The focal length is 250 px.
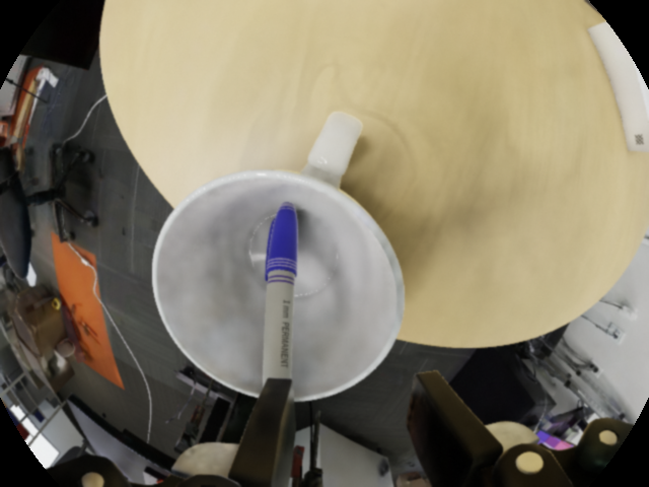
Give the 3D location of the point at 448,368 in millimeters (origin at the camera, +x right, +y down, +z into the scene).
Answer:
(681, 687, 1119)

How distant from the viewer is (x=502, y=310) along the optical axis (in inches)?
7.85

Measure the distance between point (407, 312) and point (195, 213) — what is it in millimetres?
178

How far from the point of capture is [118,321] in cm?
108.8

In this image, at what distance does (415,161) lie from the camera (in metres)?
0.17

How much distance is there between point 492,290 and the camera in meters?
0.19

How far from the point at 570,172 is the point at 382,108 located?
0.707ft

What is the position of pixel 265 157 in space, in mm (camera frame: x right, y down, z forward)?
(-43, -62, 168)

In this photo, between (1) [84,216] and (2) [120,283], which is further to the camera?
(2) [120,283]

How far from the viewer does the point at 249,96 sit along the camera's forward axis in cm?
15.5

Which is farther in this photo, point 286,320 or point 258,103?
point 258,103

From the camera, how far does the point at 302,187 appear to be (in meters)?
0.15

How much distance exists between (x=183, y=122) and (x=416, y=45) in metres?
0.19

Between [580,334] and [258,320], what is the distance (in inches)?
69.74

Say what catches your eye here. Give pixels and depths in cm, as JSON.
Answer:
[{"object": "marker", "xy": [282, 365], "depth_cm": 11.2}, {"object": "office chair", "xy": [55, 194], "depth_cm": 73.3}]

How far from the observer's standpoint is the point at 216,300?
15.4cm

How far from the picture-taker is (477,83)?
5.72 inches

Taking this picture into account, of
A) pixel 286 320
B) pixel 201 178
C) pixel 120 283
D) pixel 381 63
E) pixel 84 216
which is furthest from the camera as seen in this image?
pixel 120 283
